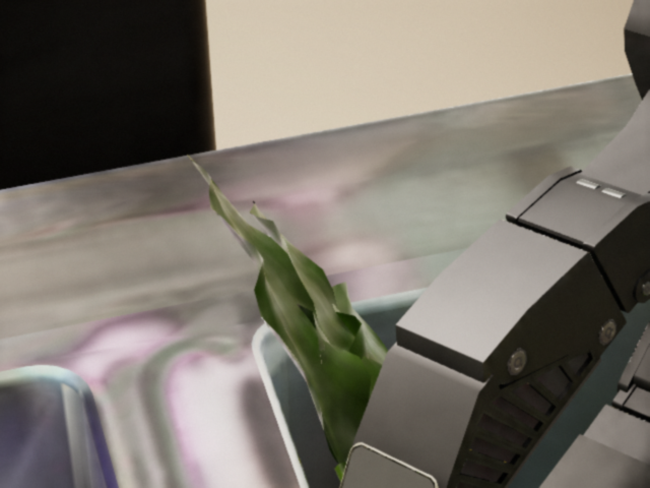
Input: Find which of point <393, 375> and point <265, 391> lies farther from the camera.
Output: point <265, 391>
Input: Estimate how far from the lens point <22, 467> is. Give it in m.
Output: 0.695 metres
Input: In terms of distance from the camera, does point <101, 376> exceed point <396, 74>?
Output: no
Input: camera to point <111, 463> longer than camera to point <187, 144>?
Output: no
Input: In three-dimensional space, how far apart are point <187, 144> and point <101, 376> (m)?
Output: 0.362 metres
